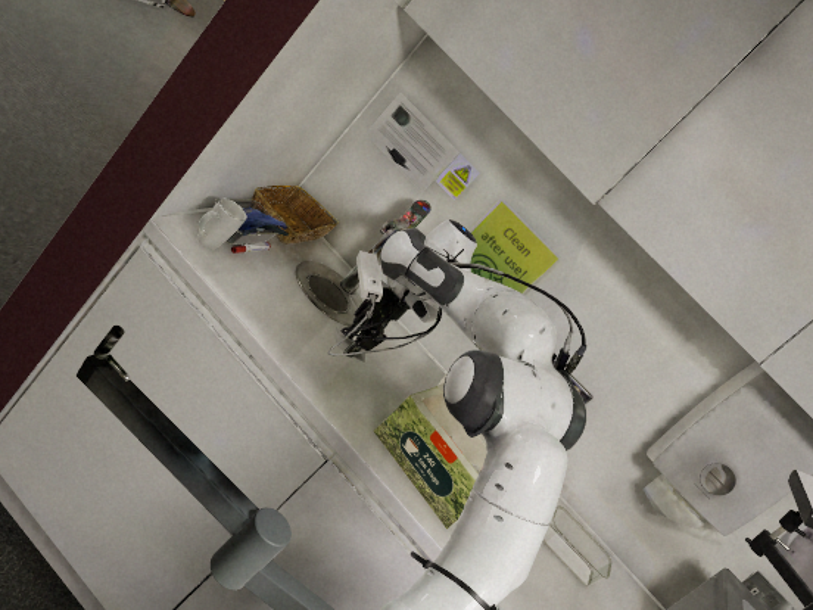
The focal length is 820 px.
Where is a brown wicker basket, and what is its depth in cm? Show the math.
Pixel: (307, 227)
Edge pixels: (266, 188), (316, 238)
Apparent size = √((316 - 266)² + (238 - 188)²) = 71 px
Physical size ≈ 18.2 cm
Distance = focal length · physical size / apparent size = 820 · 18.2 / 71 = 210.2 cm
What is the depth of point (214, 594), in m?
1.79
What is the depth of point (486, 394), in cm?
108.0
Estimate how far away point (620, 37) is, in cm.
160.8
